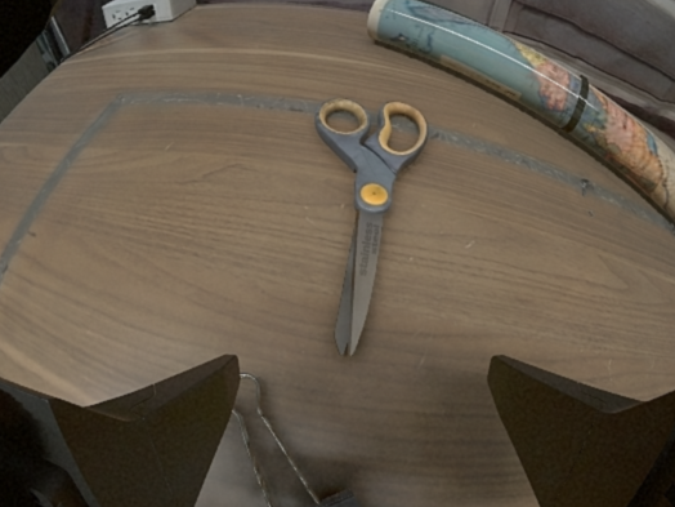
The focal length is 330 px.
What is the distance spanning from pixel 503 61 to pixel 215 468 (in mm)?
386

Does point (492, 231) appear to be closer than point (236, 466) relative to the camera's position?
No

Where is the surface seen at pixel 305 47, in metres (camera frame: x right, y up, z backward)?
(-0.034, 0.225, -0.317)

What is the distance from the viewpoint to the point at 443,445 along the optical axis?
0.138 m

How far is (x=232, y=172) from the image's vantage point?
213 mm

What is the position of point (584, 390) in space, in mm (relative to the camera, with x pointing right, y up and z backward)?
(62, -33, -63)

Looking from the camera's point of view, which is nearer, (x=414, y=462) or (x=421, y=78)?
(x=414, y=462)

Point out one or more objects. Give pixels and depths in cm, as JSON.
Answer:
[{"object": "scissors", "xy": [370, 214], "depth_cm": 19.1}]

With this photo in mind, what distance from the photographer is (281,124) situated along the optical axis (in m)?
0.242

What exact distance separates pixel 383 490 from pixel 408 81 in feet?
1.070

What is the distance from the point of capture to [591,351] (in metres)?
0.167

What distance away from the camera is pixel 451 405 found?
149mm

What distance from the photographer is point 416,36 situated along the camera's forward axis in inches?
11.44

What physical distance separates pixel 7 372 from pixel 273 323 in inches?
7.22

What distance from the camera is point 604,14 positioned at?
0.275m

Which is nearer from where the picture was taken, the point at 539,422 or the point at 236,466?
the point at 539,422

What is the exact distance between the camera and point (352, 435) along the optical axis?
0.139 meters

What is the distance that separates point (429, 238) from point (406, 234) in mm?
15
